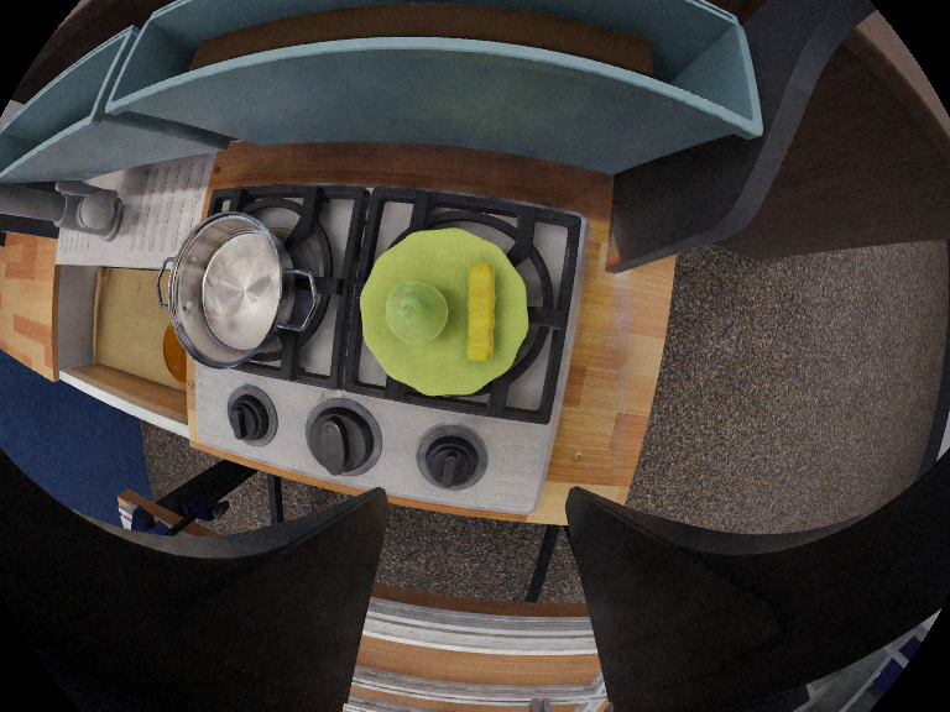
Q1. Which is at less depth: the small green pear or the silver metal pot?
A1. The small green pear.

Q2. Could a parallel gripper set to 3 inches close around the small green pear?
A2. Yep.

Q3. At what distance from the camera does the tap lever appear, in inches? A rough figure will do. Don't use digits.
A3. Seven inches.

